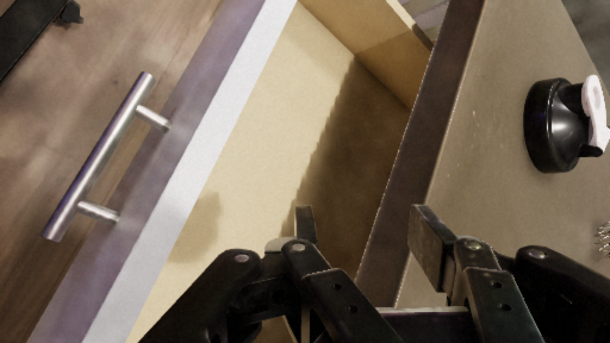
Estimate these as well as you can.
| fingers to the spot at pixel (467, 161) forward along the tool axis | 11.9 centimetres |
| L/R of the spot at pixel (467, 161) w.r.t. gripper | Right |
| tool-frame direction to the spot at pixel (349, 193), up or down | Down |
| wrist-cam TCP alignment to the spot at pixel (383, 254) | Right 3.4 centimetres, down 6.2 centimetres |
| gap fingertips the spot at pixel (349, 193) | 27.7 centimetres |
